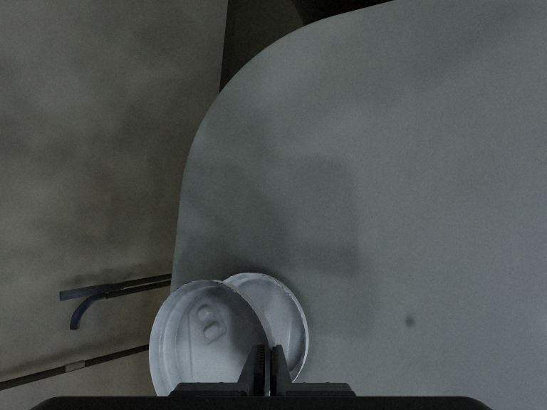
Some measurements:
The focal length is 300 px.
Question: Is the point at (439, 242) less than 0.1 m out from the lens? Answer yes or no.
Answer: No

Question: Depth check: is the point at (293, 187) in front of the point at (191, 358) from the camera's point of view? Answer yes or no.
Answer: No

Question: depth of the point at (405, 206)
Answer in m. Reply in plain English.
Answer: The depth is 0.214 m.

